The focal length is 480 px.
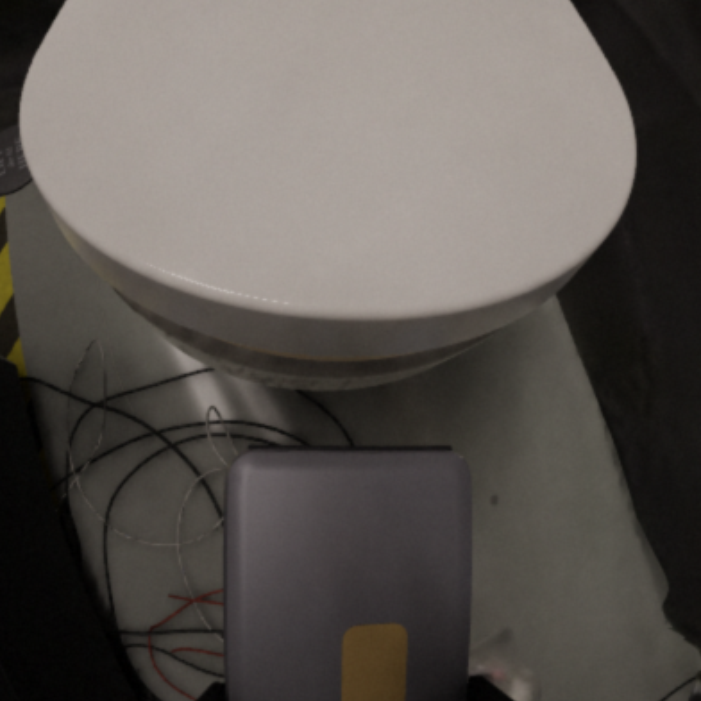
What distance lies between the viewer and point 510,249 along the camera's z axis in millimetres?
160

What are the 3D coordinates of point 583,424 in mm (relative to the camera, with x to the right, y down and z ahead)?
(335, 103, 627)

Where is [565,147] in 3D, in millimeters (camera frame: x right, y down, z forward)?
(94, -87, 180)

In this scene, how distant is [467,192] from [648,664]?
812 mm

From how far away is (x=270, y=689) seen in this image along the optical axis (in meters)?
0.093

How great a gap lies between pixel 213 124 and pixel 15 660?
44.3cm

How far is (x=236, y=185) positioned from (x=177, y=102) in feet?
0.165

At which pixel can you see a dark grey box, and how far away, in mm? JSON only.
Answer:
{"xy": [347, 614], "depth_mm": 102}

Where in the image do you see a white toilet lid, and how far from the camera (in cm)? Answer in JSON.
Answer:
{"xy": [371, 108], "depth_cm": 17.0}

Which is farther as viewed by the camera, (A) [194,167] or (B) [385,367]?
(B) [385,367]

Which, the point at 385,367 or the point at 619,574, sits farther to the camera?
the point at 619,574

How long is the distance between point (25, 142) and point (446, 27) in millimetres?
197

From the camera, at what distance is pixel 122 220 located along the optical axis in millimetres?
147

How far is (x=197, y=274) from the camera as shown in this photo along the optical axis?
0.473 feet

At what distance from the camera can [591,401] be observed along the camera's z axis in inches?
25.03

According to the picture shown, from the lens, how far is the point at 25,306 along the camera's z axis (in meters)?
0.576

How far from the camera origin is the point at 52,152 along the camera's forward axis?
0.152 m

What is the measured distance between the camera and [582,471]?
61.1cm

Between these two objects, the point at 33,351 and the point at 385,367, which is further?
the point at 33,351
